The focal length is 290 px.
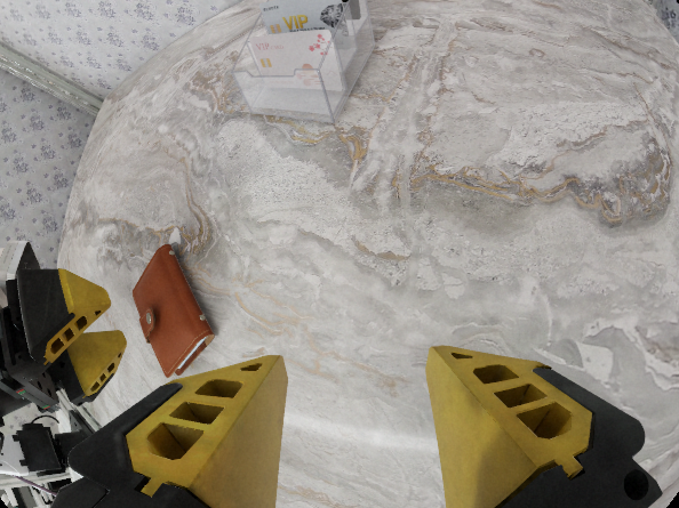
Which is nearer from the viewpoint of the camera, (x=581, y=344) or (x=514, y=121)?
(x=581, y=344)

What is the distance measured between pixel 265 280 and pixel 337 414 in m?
0.109

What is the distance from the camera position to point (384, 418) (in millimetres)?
161

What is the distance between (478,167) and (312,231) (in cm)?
12.1

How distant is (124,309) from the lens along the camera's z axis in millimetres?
282

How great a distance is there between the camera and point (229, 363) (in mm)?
210

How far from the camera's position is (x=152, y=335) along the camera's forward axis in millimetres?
225

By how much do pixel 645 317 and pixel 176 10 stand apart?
71.2 centimetres

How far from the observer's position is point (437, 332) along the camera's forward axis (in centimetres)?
16.0

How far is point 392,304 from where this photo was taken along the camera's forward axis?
0.173 metres

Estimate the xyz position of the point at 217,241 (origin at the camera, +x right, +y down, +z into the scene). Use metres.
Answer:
(-0.105, -0.011, 0.234)

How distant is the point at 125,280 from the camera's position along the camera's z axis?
0.289 m

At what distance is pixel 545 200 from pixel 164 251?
12.27 inches

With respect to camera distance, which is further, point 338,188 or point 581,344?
point 338,188

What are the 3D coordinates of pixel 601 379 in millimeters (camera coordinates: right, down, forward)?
(161, 78, 114)

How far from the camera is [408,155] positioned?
0.185 meters
